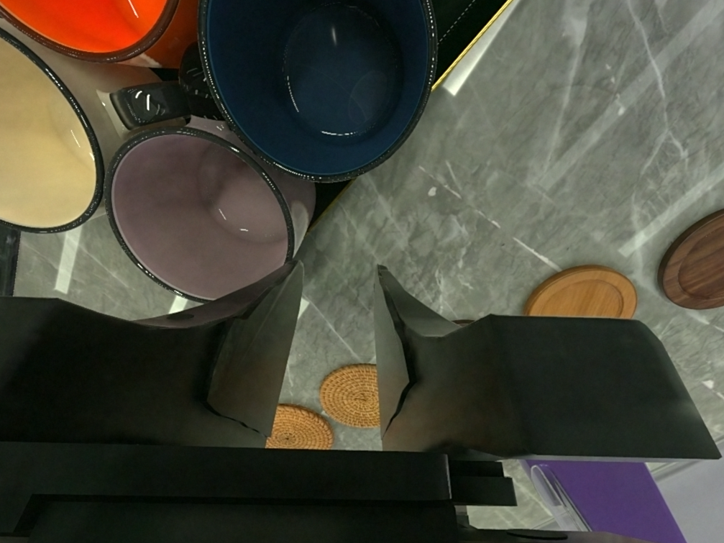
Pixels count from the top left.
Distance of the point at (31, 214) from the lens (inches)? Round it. The point at (31, 214) sits about 7 inches away.
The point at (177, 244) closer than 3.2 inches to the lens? no
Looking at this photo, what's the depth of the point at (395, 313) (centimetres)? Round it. 9 centimetres, roughly.
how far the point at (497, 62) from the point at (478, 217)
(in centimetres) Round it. The distance is about 10 centimetres.
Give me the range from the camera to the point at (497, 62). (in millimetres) It's about 190 millimetres away.
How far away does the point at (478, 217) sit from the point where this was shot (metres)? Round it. Looks like 0.24 metres.
